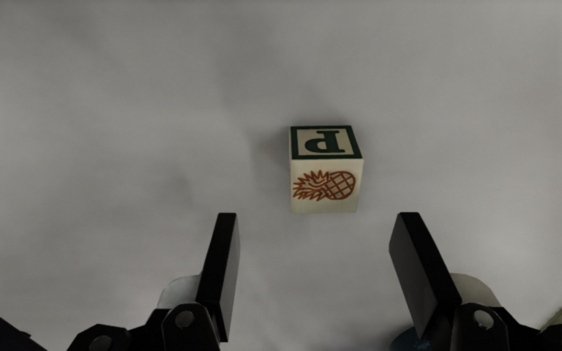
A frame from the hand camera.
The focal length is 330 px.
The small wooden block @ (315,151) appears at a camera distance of 13.5 cm.
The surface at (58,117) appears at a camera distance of 15.3 cm.
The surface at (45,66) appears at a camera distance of 13.9 cm.
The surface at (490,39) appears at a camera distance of 13.2 cm.
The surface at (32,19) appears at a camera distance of 12.8 cm.
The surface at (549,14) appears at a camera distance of 12.6 cm.
